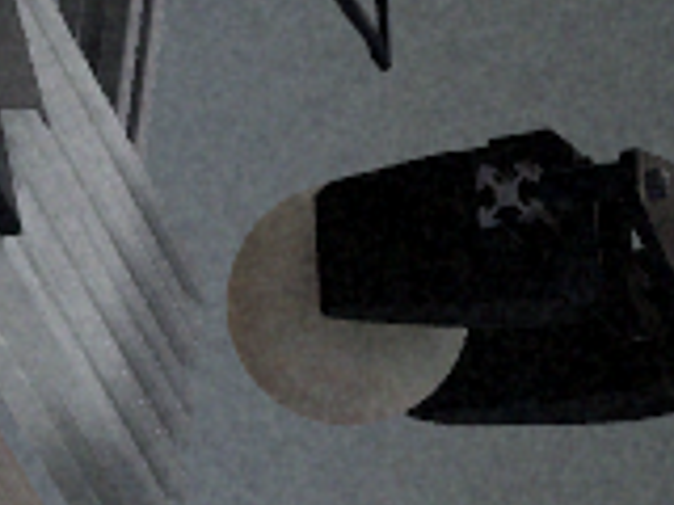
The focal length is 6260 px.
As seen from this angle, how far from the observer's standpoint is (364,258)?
41.64 inches

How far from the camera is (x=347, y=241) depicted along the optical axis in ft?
3.48

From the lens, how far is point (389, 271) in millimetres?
1055

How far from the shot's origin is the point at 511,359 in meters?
1.09

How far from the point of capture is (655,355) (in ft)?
3.56

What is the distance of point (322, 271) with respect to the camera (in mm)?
1060

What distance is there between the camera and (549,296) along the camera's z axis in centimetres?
103.3
